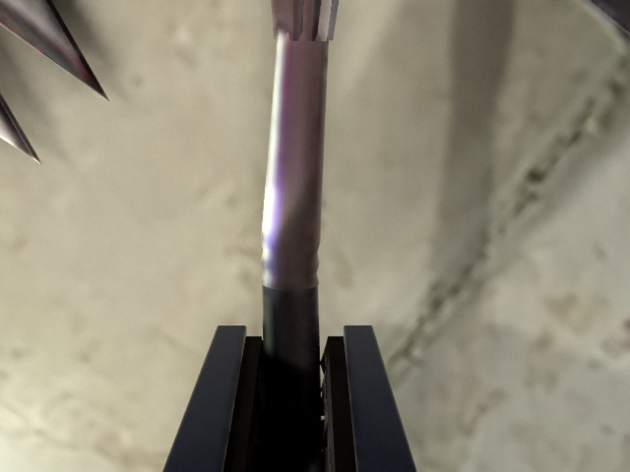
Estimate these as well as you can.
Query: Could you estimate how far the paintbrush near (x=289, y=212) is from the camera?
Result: Depth: 102 millimeters.
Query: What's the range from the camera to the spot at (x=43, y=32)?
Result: 121 millimeters or so.
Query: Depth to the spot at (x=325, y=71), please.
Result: 99 millimeters, roughly.
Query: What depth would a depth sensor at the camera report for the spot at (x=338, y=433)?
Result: Approximately 88 millimeters.
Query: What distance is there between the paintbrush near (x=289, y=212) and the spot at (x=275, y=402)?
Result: Roughly 25 millimeters in a straight line.
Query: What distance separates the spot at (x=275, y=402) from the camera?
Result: About 110 millimeters.
